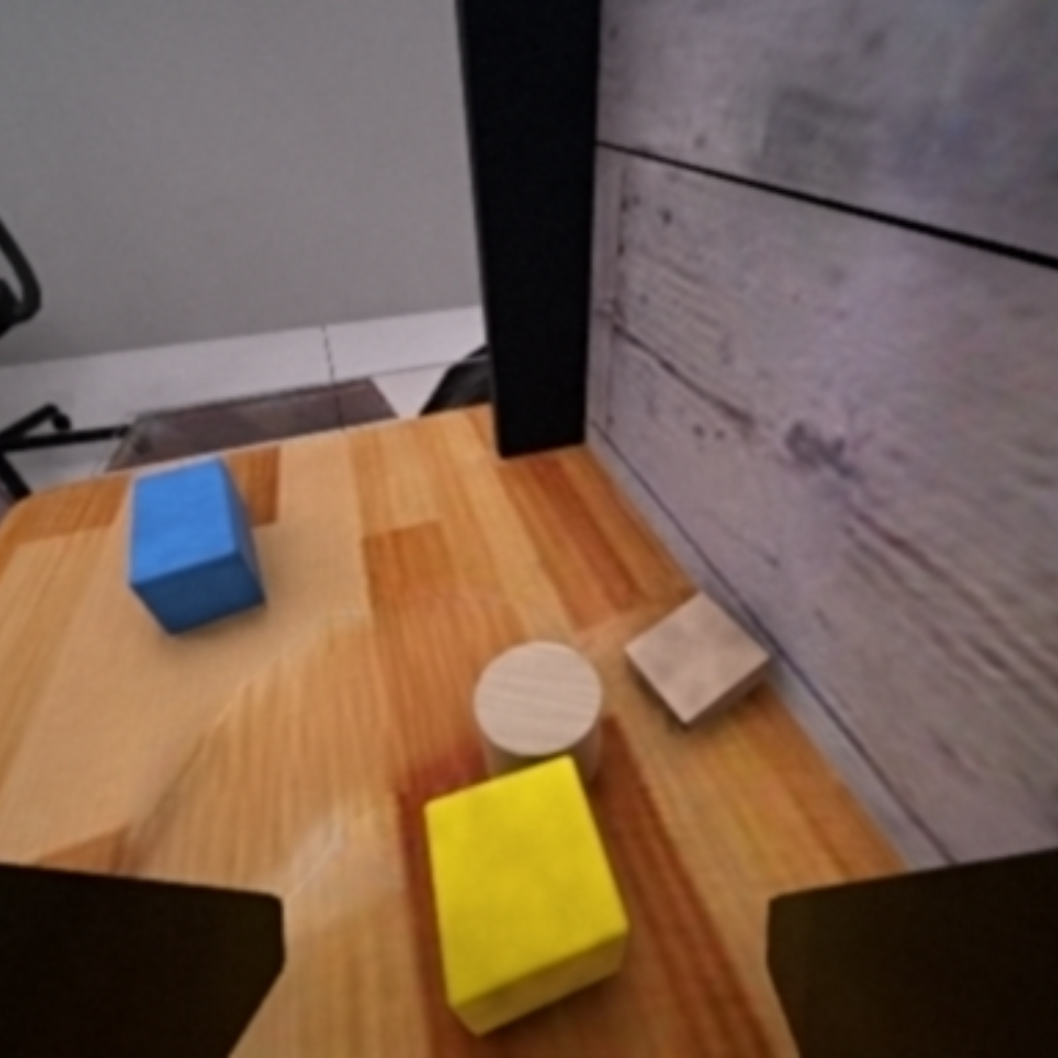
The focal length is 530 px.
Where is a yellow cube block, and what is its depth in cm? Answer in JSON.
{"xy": [527, 943], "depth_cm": 8.8}
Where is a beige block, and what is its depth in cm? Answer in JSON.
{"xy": [673, 662], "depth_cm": 15.4}
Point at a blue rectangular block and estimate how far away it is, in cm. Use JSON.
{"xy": [194, 557], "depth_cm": 16.4}
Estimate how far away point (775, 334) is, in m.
0.124
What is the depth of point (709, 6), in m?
0.119
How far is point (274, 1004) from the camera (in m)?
0.106
